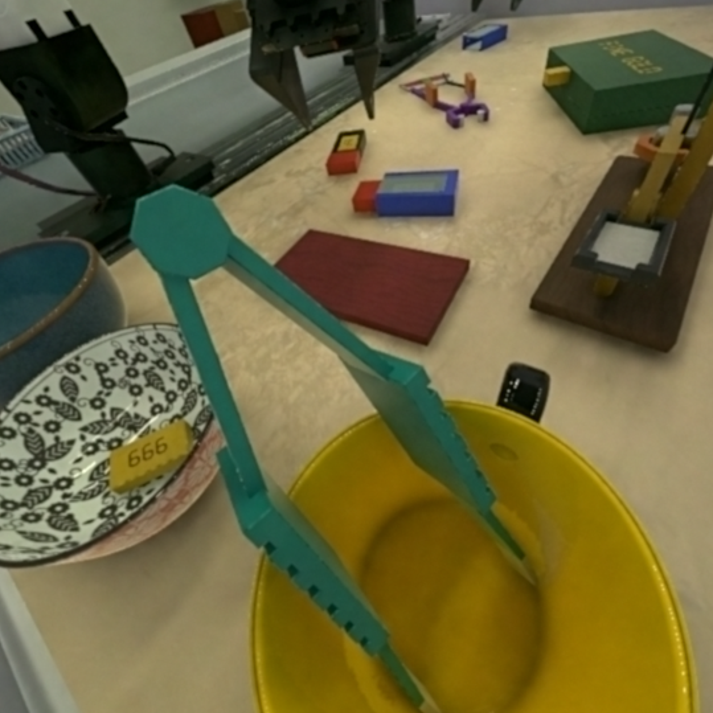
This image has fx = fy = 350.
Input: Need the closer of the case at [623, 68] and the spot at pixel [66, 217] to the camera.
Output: Measured from the camera, the closer of the case at [623, 68] and the spot at pixel [66, 217] is the case at [623, 68].
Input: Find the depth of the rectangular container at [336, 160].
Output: The range from the camera to the rectangular container at [336, 160] is 39.4 centimeters.
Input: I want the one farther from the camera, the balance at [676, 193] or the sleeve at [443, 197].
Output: Of the pair the balance at [676, 193] and the sleeve at [443, 197], the one farther out is the sleeve.
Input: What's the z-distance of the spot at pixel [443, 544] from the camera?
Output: From the viewpoint of this photo, the spot at pixel [443, 544] is 15.5 centimeters away.
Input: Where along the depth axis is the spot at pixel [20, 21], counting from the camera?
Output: The distance between the lens and the spot at pixel [20, 21] is 27.4 centimeters.
